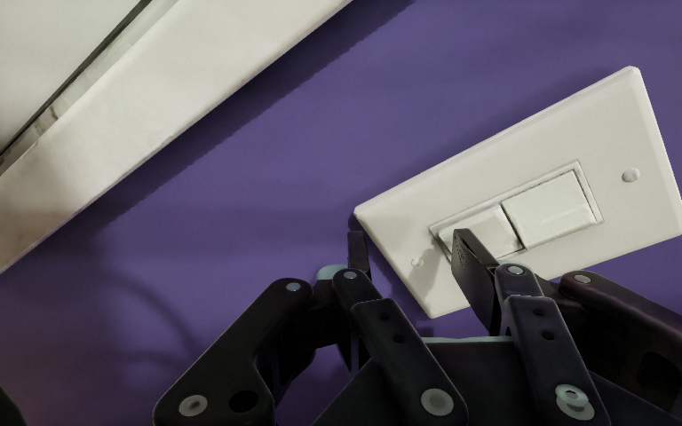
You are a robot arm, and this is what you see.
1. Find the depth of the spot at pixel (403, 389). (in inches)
From the viewpoint of this photo, the spot at pixel (403, 389) is 3.0 inches away.
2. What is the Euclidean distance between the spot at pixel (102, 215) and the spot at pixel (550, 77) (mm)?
distance from the spot at pixel (102, 215) to the spot at pixel (550, 77) is roughly 241 millimetres
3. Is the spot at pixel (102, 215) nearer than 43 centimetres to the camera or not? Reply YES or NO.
YES
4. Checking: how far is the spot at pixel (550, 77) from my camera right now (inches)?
The spot at pixel (550, 77) is at a depth of 6.0 inches.
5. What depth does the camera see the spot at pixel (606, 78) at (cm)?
The z-distance from the camera to the spot at pixel (606, 78) is 14.6 centimetres.
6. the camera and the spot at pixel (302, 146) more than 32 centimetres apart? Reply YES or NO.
NO
